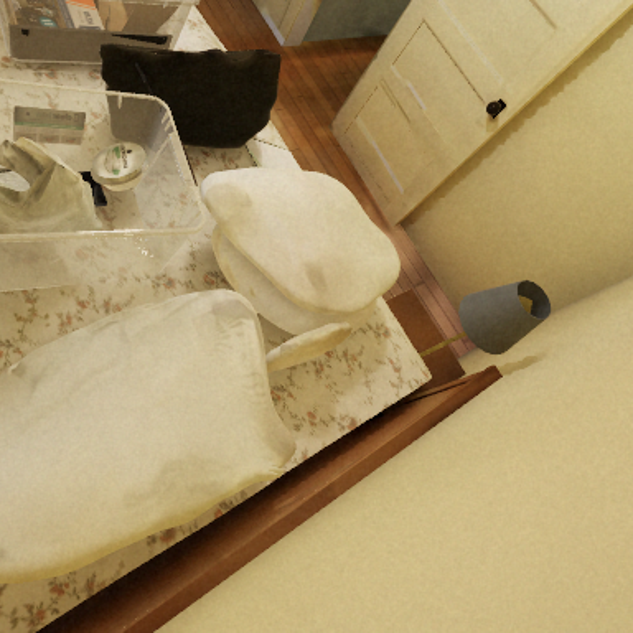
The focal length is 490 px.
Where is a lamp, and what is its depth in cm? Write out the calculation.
Pixel: (526, 305)
Opposite edges: (475, 291), (490, 354)
Span in the image = √((490 - 475)² + (354 - 291)²) = 65 px
Physical span ≈ 17.1 cm
Depth = focal length · physical span / span in the image = 490 · 17.1 / 65 = 128.9 cm
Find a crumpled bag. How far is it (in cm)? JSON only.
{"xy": [40, 198], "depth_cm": 84.0}
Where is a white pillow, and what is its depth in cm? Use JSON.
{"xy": [51, 436], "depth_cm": 83.9}
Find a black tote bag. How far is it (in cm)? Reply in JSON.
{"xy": [228, 81], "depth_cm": 125.6}
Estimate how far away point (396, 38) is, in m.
2.285
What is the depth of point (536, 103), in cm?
195.9
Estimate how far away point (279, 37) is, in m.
2.959
